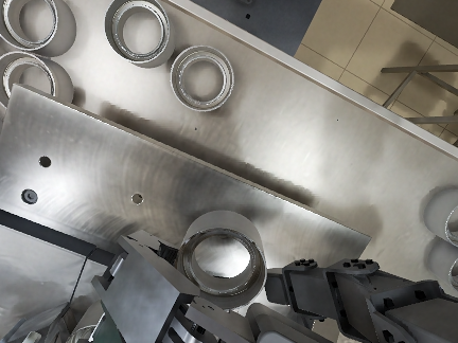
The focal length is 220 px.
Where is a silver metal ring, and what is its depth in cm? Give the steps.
Pixel: (236, 294)
Opposite edges: (184, 236), (266, 280)
Apparent size = √((266 − 184)² + (280 − 236)²) = 93 px
Real size ≈ 7.0 cm
Distance from the camera = focal length × real size ÷ apparent size = 220 × 7.0 ÷ 93 = 16.6 cm
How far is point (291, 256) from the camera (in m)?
0.230
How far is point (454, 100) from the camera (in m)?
1.054
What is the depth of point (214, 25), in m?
0.255
